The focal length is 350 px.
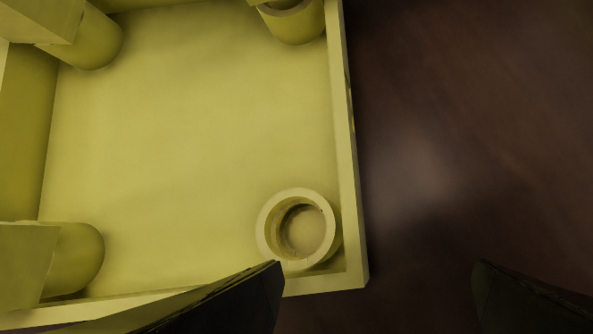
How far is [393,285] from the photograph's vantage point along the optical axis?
157 millimetres

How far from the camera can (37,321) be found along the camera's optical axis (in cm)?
16.7

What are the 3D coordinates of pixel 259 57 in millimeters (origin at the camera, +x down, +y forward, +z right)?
(-59, 194, -14)

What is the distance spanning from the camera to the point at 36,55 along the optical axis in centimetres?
21.4

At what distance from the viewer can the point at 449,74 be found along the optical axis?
166 millimetres

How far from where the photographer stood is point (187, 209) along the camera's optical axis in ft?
0.615

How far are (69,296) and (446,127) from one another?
19.3cm

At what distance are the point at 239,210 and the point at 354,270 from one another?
68 mm

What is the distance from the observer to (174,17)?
8.40 inches

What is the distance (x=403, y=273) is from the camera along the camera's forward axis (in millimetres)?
156

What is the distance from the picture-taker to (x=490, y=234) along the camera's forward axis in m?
0.147

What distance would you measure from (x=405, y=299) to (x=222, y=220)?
93 mm

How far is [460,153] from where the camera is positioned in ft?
0.518

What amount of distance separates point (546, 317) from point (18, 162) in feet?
0.733

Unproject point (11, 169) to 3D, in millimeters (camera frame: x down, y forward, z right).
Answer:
(-1, 199, -120)

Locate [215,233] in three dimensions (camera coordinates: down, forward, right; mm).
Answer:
(30, 181, -31)

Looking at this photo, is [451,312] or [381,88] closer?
[451,312]

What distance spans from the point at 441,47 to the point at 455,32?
1.2 cm

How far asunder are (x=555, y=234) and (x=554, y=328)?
11.0 cm
